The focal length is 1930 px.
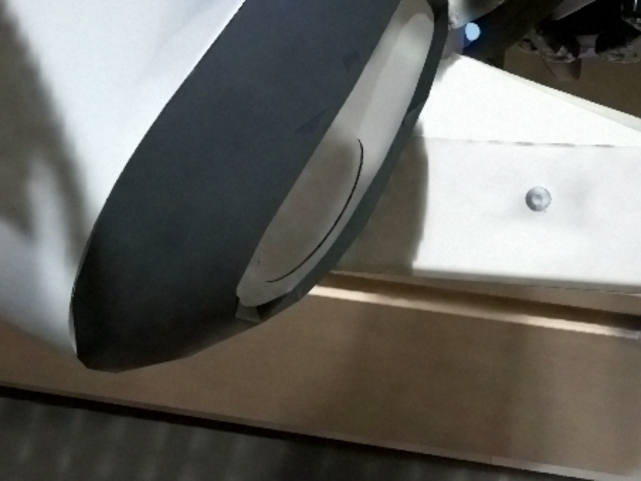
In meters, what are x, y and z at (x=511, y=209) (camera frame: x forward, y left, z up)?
(0.463, -0.046, 0.007)

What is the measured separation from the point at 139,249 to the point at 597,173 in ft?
0.487

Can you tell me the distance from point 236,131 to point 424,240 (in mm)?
136

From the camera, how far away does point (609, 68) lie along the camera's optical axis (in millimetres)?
740

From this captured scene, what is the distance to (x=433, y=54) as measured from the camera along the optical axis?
39.0 centimetres

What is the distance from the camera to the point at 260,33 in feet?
1.122

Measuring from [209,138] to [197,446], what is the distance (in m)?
0.800

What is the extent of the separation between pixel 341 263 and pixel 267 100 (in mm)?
140

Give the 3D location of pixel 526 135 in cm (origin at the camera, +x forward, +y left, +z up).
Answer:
(45.8, -4.9, 2.5)

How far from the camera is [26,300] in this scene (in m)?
0.358

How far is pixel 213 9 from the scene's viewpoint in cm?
34.0

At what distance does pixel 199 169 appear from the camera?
1.120 ft

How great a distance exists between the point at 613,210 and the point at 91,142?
0.161 m

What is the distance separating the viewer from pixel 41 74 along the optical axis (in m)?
0.338

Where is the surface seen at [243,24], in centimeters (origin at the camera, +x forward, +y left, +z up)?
(34.1, 1.4, 3.8)

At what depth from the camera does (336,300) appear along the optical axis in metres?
0.953

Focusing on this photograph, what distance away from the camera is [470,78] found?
0.470m
